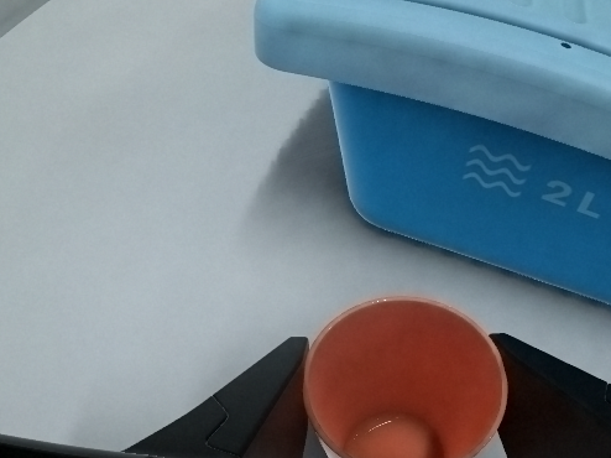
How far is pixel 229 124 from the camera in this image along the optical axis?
0.247m

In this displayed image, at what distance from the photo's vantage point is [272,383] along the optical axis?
0.078 meters

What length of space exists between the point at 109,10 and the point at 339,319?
0.389m

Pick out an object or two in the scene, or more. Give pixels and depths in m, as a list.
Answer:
- orange cup (416, 393): 0.125 m

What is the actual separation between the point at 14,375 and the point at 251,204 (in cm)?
12.1

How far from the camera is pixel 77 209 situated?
0.708 feet

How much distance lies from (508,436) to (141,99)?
0.850 ft

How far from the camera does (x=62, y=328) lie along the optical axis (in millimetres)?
174

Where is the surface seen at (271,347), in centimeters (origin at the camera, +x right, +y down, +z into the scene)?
(-1.2, 4.0, 16.4)

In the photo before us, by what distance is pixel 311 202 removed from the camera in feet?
0.677

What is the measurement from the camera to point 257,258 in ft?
0.620

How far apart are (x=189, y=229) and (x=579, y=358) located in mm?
160

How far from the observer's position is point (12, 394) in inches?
6.15

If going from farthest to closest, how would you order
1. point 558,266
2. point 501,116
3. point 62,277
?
point 62,277 > point 558,266 > point 501,116

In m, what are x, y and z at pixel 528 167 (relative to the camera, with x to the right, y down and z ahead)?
(0.062, -0.018, 0.127)

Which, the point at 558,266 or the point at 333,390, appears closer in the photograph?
the point at 333,390

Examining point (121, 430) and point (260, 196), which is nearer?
point (121, 430)

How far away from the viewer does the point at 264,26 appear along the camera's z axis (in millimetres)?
121
